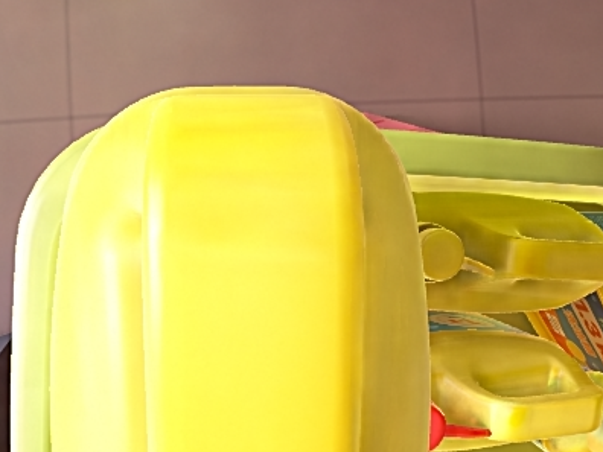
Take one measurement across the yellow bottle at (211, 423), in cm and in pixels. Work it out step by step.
Actual size ≈ 7.0 cm
Endpoints: (50, 423), (429, 423)
Size in pixels = 429 − 50 = 379 px
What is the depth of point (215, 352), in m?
0.077
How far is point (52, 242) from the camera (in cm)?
31.5
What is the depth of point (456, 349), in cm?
42.9
